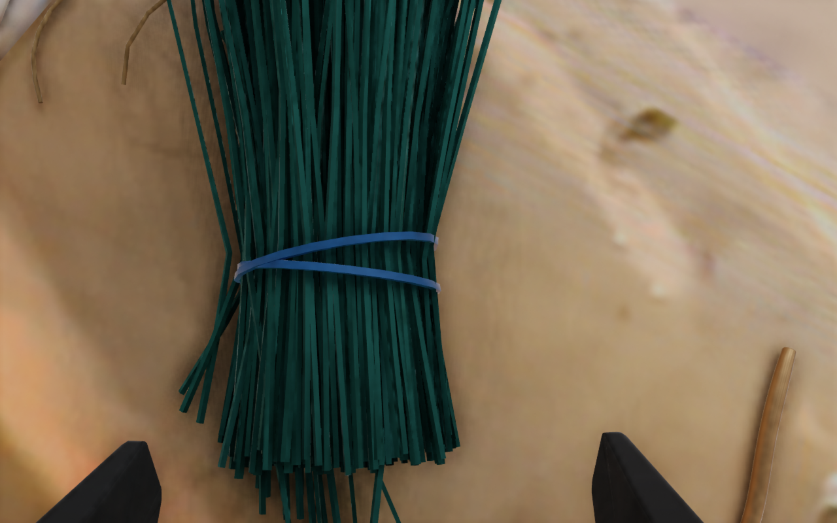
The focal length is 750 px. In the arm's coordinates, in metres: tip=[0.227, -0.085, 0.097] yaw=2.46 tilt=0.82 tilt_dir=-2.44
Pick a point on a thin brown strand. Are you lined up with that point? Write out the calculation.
Thin brown strand: pixel (34, 48)
Where the gripper would land if lowered vertically: (360, 454)
Gap right in the image ≈ -0.069 m
Gap up in the image ≈ 0.085 m
Image right, in the arm's axes = (cos(yaw), sin(yaw)) = (cos(2.46), sin(2.46)) = (-0.777, 0.630)
Image up, in the arm's axes = (-sin(yaw), cos(yaw)) = (-0.630, -0.777)
Move = gap right × image right + gap up × image up = -0.069 × (-0.777, 0.630) + 0.085 × (-0.630, -0.777) = (0.000, -0.110) m
Target = tip + move = (0.227, -0.085) + (0.000, -0.110) = (0.227, -0.195) m
Distance to move = √(0.000² + (-0.110)²) = 0.110 m
Lined up (within 0.02 m)? 0.110 ≥ 0.02, so no
